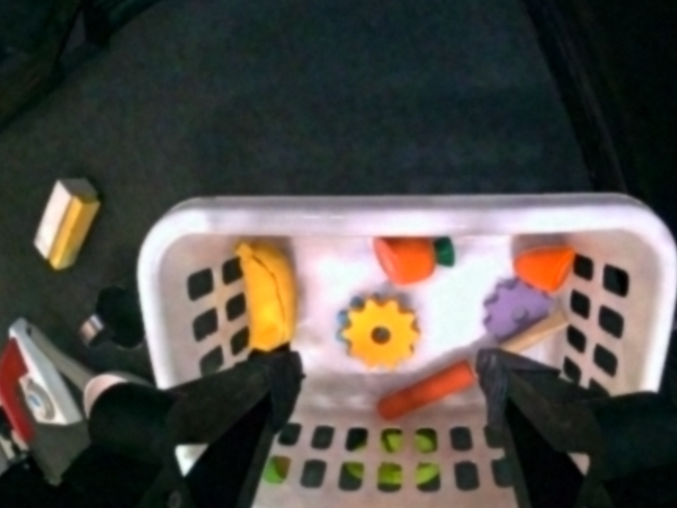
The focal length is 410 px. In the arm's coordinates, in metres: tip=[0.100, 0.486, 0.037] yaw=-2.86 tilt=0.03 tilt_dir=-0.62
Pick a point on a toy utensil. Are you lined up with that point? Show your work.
Toy utensil: at (409, 403)
Spot straight below the gripper: (397, 277)
Offset right in the picture ≈ 0.008 m
Offset up in the picture ≈ -0.097 m
Picture right, in the arm's axes = (cos(yaw), sin(yaw)) = (cos(-2.86), sin(-2.86)) = (-0.961, -0.278)
Picture up, in the arm's axes = (-sin(yaw), cos(yaw)) = (0.278, -0.961)
Move = offset right × picture right + offset up × picture up = 0.008 × (-0.961, -0.278) + (-0.097) × (0.278, -0.961) = (-0.035, 0.091) m
Target = tip + move = (0.100, 0.486) + (-0.035, 0.091) = (0.065, 0.577) m
Length of the move = √((-0.035)² + 0.091²) = 0.097 m
Lined up (within 0.02 m)? 0.097 ≥ 0.02, so no
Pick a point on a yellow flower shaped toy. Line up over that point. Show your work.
Yellow flower shaped toy: at (356, 331)
Spot straight below the gripper: (397, 277)
Offset right in the picture ≈ -0.027 m
Offset up in the picture ≈ -0.040 m
Picture right, in the arm's axes = (cos(yaw), sin(yaw)) = (cos(-2.86), sin(-2.86)) = (-0.961, -0.278)
Picture up, in the arm's axes = (-sin(yaw), cos(yaw)) = (0.278, -0.961)
Move = offset right × picture right + offset up × picture up = -0.027 × (-0.961, -0.278) + (-0.040) × (0.278, -0.961) = (0.015, 0.046) m
Target = tip + move = (0.100, 0.486) + (0.015, 0.046) = (0.115, 0.532) m
Length of the move = √(0.015² + 0.046²) = 0.048 m
Lined up to begin with (within 0.02 m)? 0.048 ≥ 0.02, so no
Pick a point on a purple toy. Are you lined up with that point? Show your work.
Purple toy: at (530, 300)
Spot straight below the gripper: (397, 277)
Offset right in the picture ≈ 0.092 m
Offset up in the picture ≈ -0.023 m
Picture right, in the arm's axes = (cos(yaw), sin(yaw)) = (cos(-2.86), sin(-2.86)) = (-0.961, -0.278)
Picture up, in the arm's axes = (-sin(yaw), cos(yaw)) = (0.278, -0.961)
Move = offset right × picture right + offset up × picture up = 0.092 × (-0.961, -0.278) + (-0.023) × (0.278, -0.961) = (-0.095, -0.003) m
Target = tip + move = (0.100, 0.486) + (-0.095, -0.003) = (0.005, 0.483) m
Length of the move = √((-0.095)² + (-0.003)²) = 0.095 m
Lined up (within 0.02 m)? 0.095 ≥ 0.02, so no
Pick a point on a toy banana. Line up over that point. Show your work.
Toy banana: at (265, 286)
Spot straight below the gripper: (397, 277)
Offset right in the picture ≈ -0.084 m
Offset up in the picture ≈ -0.006 m
Picture right, in the arm's axes = (cos(yaw), sin(yaw)) = (cos(-2.86), sin(-2.86)) = (-0.961, -0.278)
Picture up, in the arm's axes = (-sin(yaw), cos(yaw)) = (0.278, -0.961)
Move = offset right × picture right + offset up × picture up = -0.084 × (-0.961, -0.278) + (-0.006) × (0.278, -0.961) = (0.079, 0.029) m
Target = tip + move = (0.100, 0.486) + (0.079, 0.029) = (0.179, 0.515) m
Length of the move = √(0.079² + 0.029²) = 0.084 m
Lined up to begin with (within 0.02 m)? 0.084 ≥ 0.02, so no
